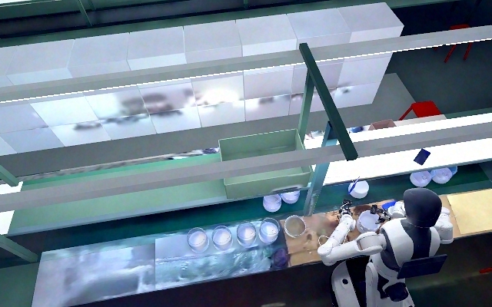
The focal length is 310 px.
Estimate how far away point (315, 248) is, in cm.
246.0
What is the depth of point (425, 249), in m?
1.829
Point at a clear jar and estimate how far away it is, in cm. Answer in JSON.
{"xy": [247, 232], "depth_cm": 252.4}
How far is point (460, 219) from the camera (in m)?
2.557
